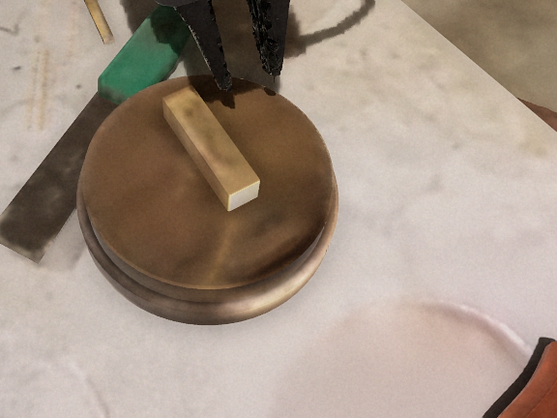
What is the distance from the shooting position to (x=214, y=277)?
25.7cm

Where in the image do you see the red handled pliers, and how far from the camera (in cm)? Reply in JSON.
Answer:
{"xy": [552, 378], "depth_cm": 26.4}

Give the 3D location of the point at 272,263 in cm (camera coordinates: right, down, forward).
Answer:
(-0.3, 2.2, 26.3)

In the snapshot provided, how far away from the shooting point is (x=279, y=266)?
263 millimetres

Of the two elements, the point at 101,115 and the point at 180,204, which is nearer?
the point at 180,204

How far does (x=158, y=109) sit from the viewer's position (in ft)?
0.963

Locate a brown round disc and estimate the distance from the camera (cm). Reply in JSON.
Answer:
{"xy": [235, 177], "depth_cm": 26.4}

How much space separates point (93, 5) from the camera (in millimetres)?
364

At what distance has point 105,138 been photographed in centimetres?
28.3

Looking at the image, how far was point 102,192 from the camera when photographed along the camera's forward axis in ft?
0.887

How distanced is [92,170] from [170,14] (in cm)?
12.1

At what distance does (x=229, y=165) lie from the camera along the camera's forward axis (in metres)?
0.266

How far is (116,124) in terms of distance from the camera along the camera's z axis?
0.287 m

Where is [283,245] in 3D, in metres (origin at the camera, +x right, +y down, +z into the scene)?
(0.002, 0.015, 0.267)

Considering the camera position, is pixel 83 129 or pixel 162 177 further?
pixel 83 129

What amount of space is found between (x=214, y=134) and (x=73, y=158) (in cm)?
8.2

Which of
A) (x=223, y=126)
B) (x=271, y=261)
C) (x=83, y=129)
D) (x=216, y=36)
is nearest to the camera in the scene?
(x=216, y=36)

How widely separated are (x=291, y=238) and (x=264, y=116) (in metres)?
0.062

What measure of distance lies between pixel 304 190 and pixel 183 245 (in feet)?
0.187
